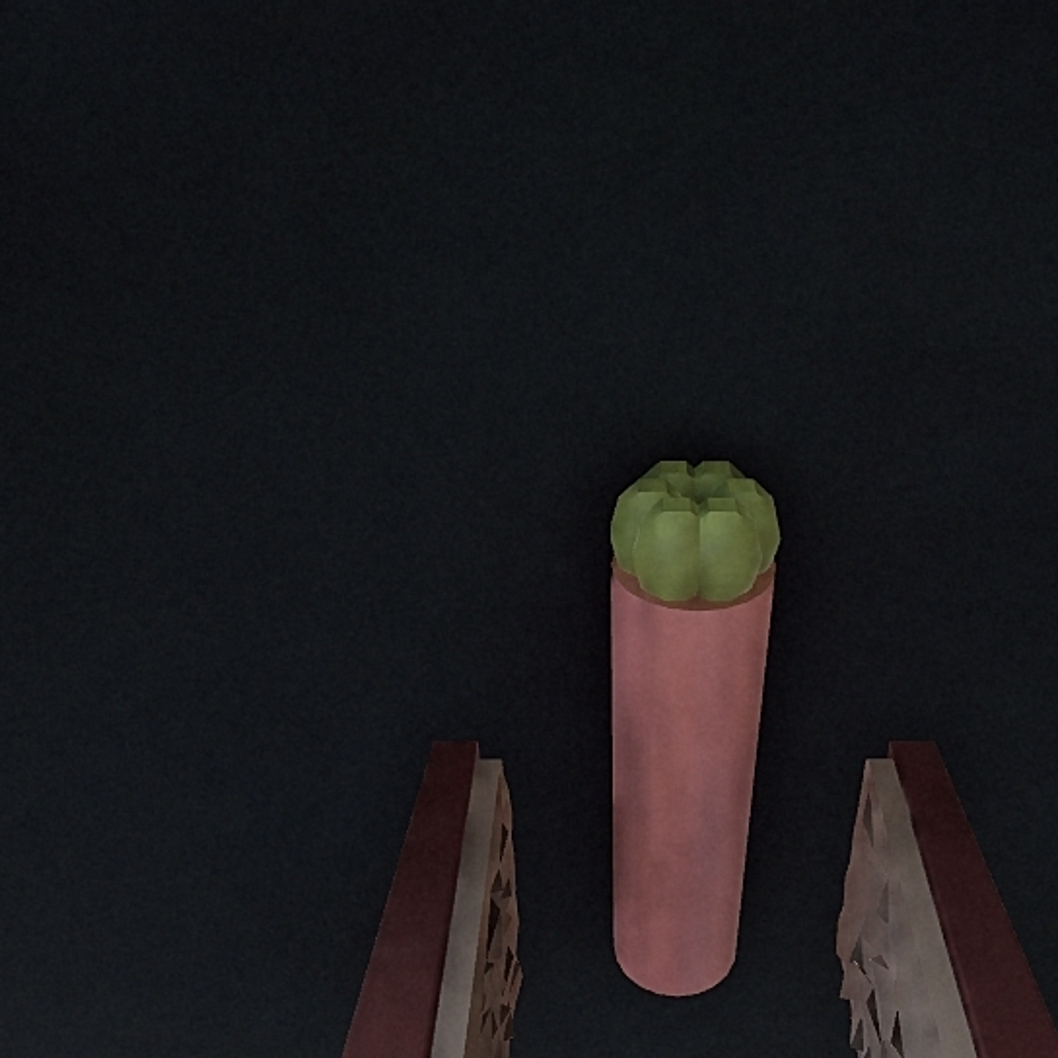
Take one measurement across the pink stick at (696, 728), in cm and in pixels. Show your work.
Actual size ≈ 1.2 cm
Edge pixels: (613, 728), (758, 728)
Size in the image = 758 − 613 = 145 px
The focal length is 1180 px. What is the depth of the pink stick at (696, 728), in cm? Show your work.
Depth = focal length × actual size / size in the image = 1180 × 1.2 / 145 = 9.8 cm
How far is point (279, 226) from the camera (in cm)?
8.0
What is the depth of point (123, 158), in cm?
7.7
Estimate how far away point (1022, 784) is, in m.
0.119
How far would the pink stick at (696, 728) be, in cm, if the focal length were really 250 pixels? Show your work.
Depth = focal length × actual size / size in the image = 250 × 1.2 / 145 = 2.1 cm
